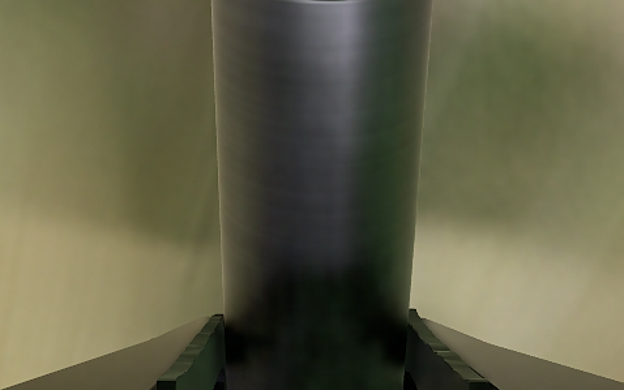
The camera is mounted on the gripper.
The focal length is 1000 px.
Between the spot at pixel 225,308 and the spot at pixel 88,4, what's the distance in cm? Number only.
8.1
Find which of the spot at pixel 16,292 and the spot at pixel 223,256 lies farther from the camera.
spot at pixel 16,292
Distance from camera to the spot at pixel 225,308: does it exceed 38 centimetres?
no
